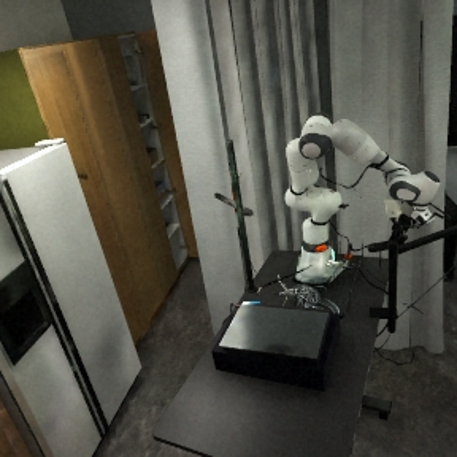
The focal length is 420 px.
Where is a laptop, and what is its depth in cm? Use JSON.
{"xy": [284, 337], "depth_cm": 143.8}
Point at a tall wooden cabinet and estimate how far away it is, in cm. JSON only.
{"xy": [140, 188], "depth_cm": 318.8}
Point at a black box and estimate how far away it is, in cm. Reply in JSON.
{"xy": [305, 370], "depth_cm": 136.3}
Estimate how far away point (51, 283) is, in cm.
204.7
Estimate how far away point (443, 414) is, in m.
2.290
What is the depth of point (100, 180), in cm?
270.4
